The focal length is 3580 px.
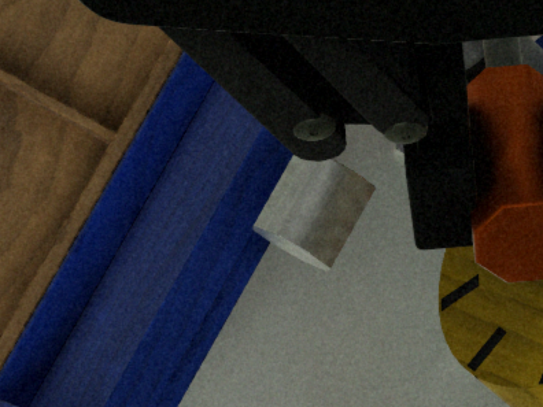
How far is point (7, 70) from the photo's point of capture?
0.638 meters

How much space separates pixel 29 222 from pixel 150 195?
24mm

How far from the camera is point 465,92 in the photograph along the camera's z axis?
39.4cm

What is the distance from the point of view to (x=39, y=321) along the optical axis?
620 millimetres

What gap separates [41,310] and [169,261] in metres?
0.042

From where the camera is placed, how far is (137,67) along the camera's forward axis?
25.09 inches

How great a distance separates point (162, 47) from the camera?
63.8cm

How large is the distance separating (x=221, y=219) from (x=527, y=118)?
0.435 ft

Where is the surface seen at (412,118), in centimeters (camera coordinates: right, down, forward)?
(1.5, -0.9, 39.3)

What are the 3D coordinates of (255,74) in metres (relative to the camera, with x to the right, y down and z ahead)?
(-0.002, -0.014, 0.384)

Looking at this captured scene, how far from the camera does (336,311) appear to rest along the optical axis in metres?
0.635

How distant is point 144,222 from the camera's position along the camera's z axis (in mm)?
617

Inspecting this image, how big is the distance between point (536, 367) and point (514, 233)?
0.240ft

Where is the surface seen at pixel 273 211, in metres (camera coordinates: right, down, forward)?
(0.000, 0.001, 0.526)

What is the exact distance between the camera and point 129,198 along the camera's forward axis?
2.046 feet

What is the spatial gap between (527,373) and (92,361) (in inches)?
5.24

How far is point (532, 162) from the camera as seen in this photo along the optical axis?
41.1 cm
